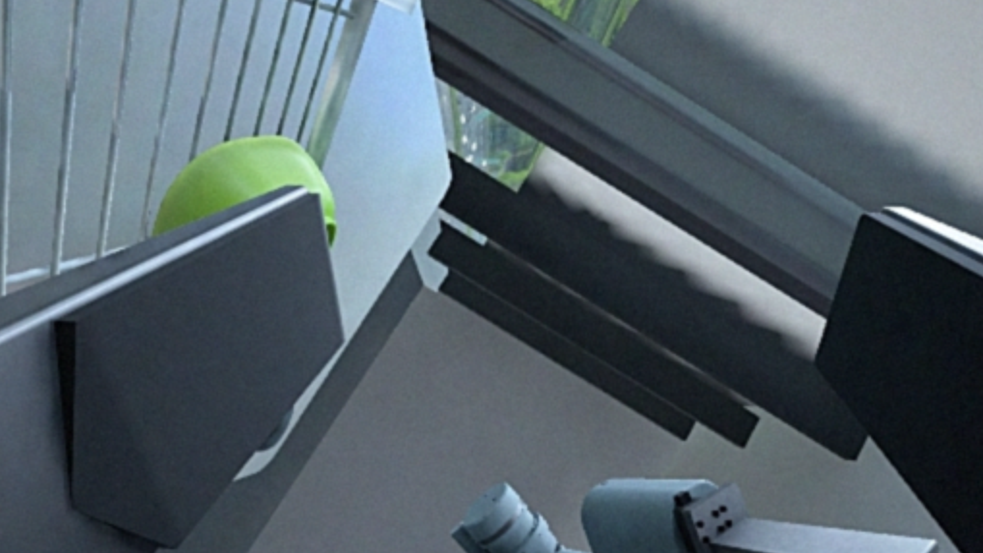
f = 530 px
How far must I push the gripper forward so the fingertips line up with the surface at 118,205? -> 278 mm.
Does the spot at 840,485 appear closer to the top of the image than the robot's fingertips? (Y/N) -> N.
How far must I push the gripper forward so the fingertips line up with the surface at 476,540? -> 221 mm.
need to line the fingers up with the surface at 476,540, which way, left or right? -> Left.
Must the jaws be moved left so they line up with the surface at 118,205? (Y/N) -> Y.
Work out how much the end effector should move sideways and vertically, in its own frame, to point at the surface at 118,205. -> 328 mm left / 58 mm down.
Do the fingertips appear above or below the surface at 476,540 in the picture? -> Above.
